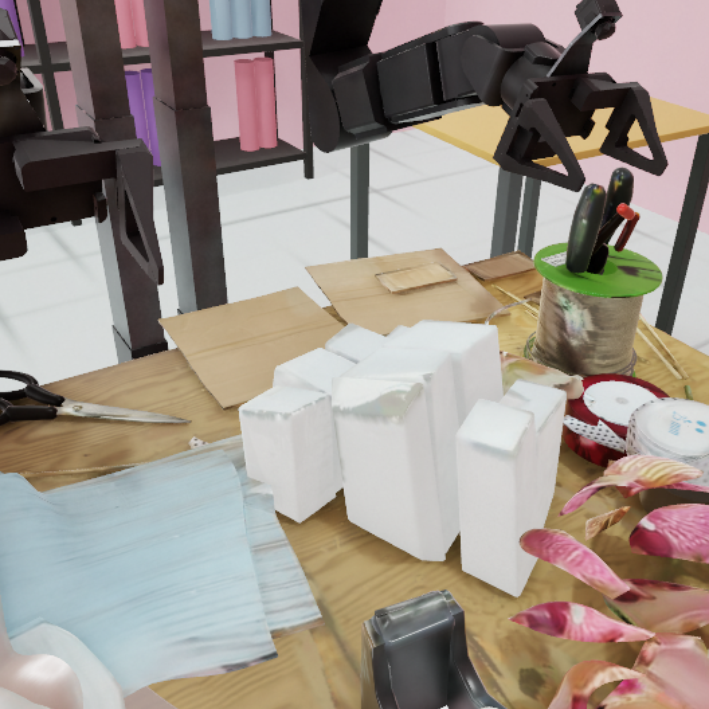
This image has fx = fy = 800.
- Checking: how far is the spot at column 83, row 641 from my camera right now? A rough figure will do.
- about 0.41 meters
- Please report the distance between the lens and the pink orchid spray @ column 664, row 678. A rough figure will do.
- about 0.35 meters
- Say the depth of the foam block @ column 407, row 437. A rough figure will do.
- about 0.46 meters
